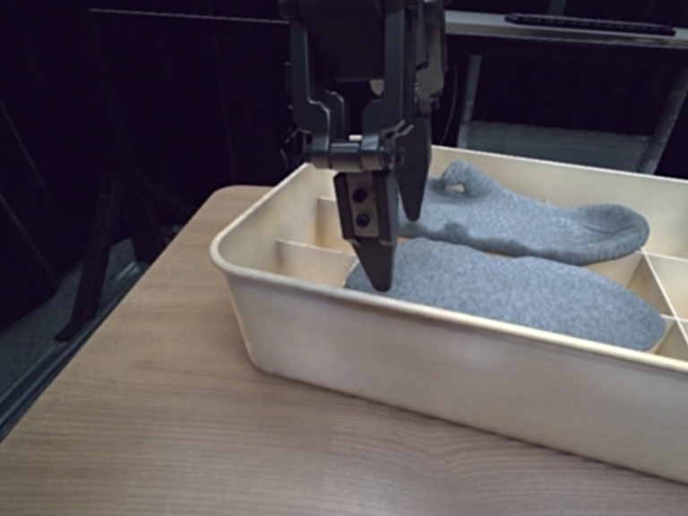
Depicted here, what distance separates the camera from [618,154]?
1487mm

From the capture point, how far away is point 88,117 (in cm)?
131.4

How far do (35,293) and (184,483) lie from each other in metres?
1.290

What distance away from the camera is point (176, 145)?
4.794 ft

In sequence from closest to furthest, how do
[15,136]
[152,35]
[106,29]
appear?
[106,29] → [15,136] → [152,35]

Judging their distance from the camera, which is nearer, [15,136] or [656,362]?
[656,362]

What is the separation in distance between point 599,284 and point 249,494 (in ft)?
0.653

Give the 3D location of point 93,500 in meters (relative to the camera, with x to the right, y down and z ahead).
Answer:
(-0.102, 0.100, 0.176)

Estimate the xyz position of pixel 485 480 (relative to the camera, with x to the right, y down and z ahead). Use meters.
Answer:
(0.065, 0.100, 0.172)

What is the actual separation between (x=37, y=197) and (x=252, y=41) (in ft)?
2.478

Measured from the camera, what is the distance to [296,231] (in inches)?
10.81

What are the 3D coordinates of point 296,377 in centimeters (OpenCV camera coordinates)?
(-2.4, 6.3, 21.4)

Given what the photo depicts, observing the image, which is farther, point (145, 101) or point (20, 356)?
point (145, 101)

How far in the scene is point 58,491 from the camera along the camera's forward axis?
180 millimetres

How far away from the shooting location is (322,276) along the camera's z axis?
25.1 centimetres

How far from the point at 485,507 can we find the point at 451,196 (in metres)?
0.191

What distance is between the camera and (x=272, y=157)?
1423 millimetres

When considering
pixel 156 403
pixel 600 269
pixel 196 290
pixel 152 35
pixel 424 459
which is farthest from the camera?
pixel 152 35

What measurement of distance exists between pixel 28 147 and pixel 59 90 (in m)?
0.187

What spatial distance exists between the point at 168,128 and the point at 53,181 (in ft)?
1.224

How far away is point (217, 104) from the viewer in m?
1.382

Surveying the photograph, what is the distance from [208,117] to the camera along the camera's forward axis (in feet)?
4.413

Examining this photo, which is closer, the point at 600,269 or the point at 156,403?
the point at 156,403
